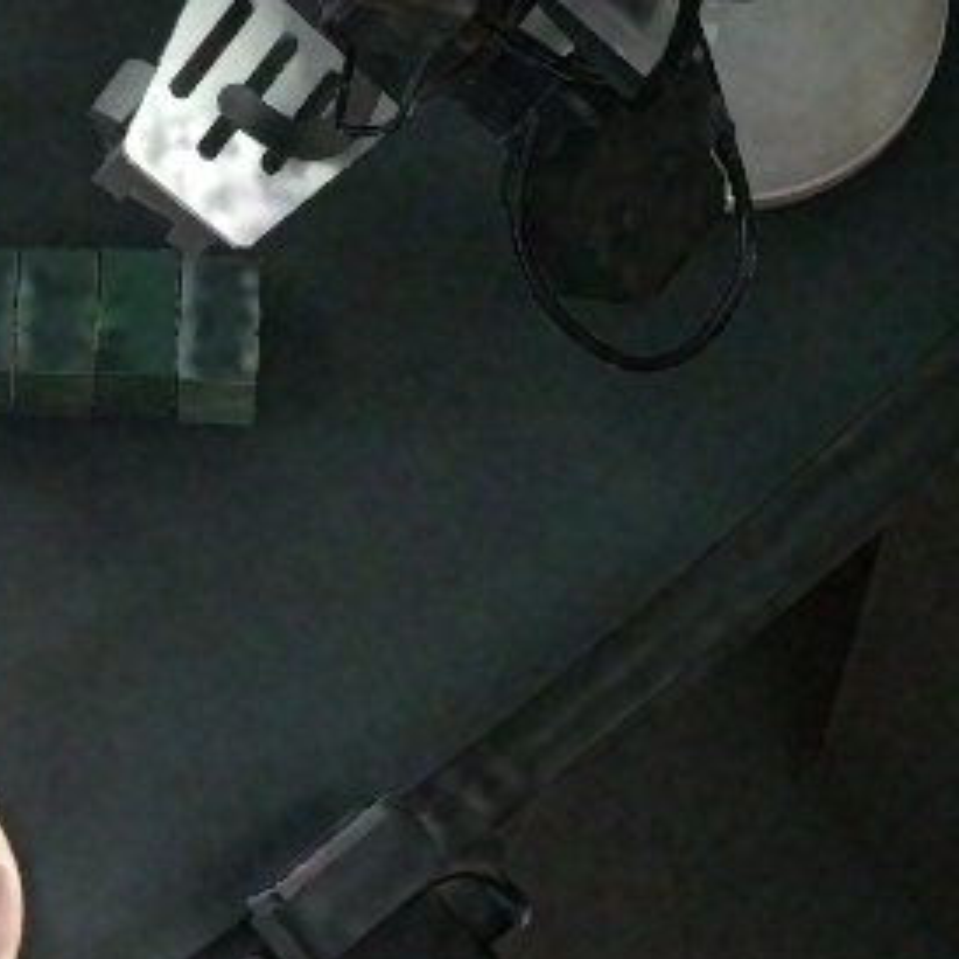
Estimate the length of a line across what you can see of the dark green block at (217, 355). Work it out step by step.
Physical span ≈ 4.8 cm
Opposite edges: (215, 423), (221, 256)
Apparent span = √((221 - 215)² + (423 - 256)²) = 167 px
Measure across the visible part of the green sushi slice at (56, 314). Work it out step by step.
Physical span ≈ 4.8 cm
Opposite edges: (56, 249), (56, 416)
Apparent span = 416 - 249 = 167 px
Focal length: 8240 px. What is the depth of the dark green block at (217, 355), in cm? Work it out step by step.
Distance = focal length · physical span / apparent span = 8240 · 4.8 / 167 = 236.8 cm
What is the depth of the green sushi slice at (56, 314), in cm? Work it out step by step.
Distance = focal length · physical span / apparent span = 8240 · 4.8 / 167 = 236.8 cm
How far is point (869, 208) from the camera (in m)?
2.28
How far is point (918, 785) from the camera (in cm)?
288.9
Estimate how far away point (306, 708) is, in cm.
224.1
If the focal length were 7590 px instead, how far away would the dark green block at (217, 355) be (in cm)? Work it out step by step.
Distance = focal length · physical span / apparent span = 7590 · 4.8 / 167 = 218.2 cm
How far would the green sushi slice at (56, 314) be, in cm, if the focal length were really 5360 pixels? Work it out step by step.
Distance = focal length · physical span / apparent span = 5360 · 4.8 / 167 = 154.1 cm
